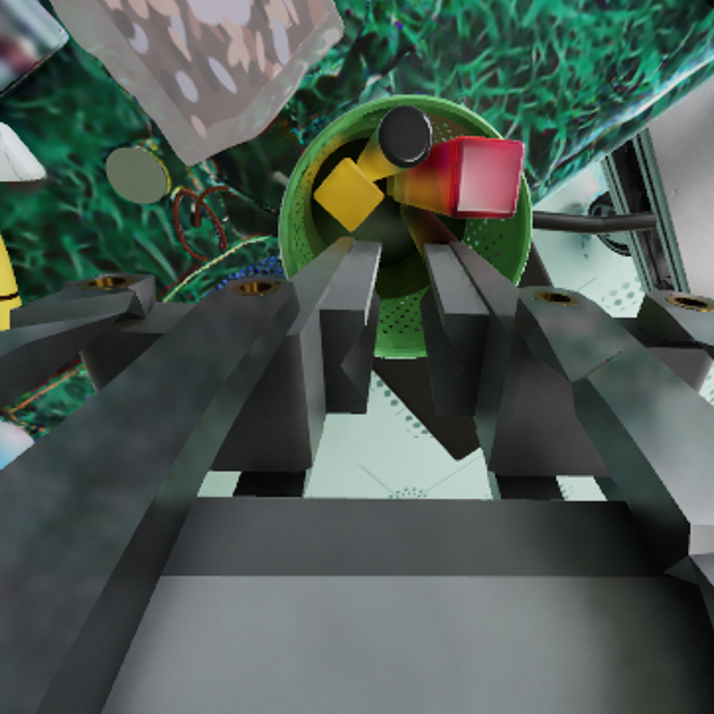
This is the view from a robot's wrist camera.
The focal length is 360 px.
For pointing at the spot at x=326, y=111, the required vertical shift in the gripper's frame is up.
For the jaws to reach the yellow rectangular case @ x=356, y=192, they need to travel 16 millimeters left, 23 millimeters up and 32 millimeters forward.
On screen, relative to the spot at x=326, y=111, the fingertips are lower.
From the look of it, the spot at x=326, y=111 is 184 millimeters from the camera.
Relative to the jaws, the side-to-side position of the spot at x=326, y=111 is 38 millimeters left.
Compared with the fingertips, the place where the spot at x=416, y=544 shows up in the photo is lower.
